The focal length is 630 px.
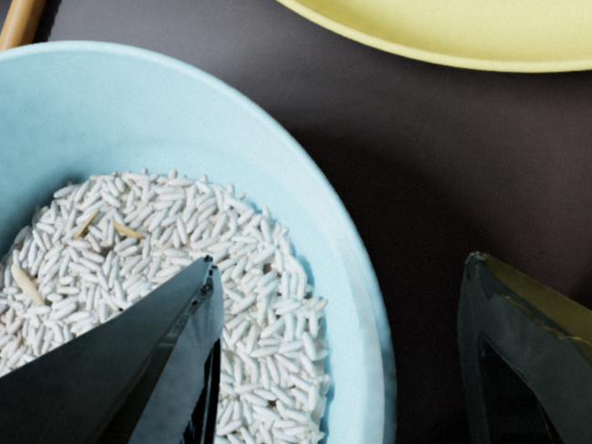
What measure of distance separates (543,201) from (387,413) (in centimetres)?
6.8

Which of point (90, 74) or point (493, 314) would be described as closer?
point (493, 314)

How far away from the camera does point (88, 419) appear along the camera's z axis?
0.045 m

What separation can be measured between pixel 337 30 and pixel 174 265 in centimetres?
6.1

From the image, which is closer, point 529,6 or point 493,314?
point 493,314

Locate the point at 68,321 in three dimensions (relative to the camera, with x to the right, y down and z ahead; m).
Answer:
(-0.051, 0.022, 0.139)

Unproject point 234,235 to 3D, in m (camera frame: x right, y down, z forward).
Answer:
(-0.014, 0.003, 0.143)

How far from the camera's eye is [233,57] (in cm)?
15.4

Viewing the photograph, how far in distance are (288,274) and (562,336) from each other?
84 millimetres

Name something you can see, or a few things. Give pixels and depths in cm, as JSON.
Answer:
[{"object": "white food", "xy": [278, 301], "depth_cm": 14.0}]

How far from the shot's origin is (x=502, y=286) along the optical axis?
80mm

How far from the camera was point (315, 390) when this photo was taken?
136 millimetres

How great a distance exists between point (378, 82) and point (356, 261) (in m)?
0.063

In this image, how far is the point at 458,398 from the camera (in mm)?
138

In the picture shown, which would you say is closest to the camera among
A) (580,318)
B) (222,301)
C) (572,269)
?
(580,318)

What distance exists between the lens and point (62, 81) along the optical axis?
0.395 feet

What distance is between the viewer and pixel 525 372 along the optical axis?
69mm

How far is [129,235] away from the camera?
0.472ft
